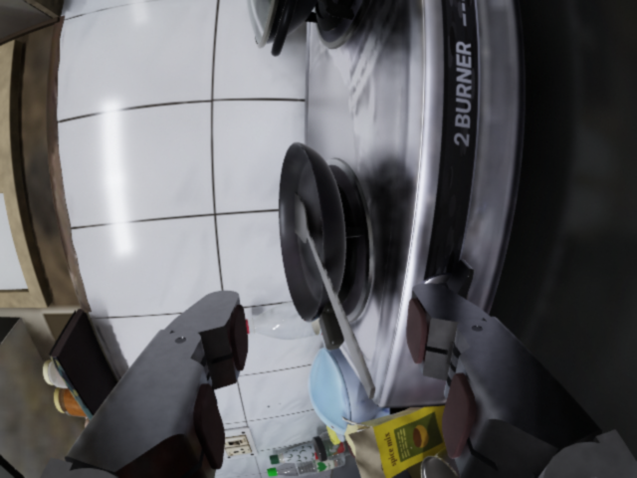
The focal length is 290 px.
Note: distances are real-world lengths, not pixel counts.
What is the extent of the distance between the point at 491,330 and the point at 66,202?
0.615 meters

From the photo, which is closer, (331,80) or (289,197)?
(331,80)

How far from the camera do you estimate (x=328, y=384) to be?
21.53 inches

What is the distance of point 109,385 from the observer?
497 mm

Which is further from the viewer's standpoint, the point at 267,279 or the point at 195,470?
the point at 267,279

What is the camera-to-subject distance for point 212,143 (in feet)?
1.486

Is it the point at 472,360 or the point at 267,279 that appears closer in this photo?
the point at 472,360

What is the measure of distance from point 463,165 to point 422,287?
0.102 metres

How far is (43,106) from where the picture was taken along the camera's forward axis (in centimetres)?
31.8

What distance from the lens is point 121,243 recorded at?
45.3cm

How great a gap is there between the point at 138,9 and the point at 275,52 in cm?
33.8

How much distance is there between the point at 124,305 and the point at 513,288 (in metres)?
0.649

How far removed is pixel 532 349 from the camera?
0.232 meters

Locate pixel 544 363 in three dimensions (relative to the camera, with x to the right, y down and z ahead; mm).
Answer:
(231, 127, 215)

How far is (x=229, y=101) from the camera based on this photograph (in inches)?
17.18

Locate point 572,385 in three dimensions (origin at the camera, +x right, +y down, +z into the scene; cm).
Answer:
(24.4, 14.1, 17.8)

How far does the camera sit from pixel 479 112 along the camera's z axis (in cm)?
17.9
